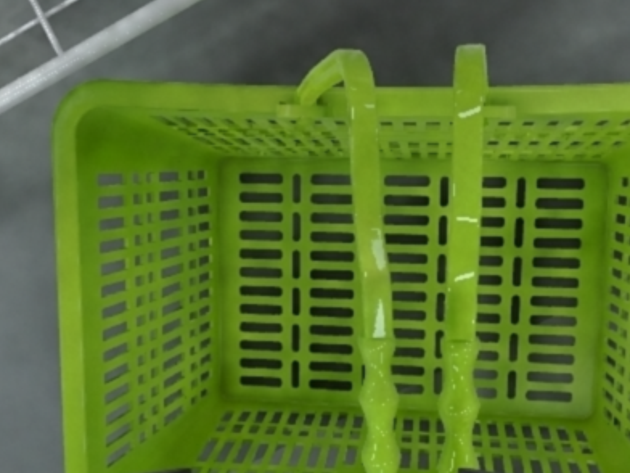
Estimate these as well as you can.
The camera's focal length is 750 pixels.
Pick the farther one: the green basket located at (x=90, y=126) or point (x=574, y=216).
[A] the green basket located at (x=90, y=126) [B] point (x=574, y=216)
[B] point (x=574, y=216)
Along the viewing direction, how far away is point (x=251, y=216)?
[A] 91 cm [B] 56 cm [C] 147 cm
[B] 56 cm
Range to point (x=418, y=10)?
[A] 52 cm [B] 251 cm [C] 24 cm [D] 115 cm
[A] 52 cm
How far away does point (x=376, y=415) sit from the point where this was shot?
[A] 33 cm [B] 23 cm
[B] 23 cm
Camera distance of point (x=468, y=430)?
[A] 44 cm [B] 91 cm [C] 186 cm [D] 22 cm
[D] 22 cm
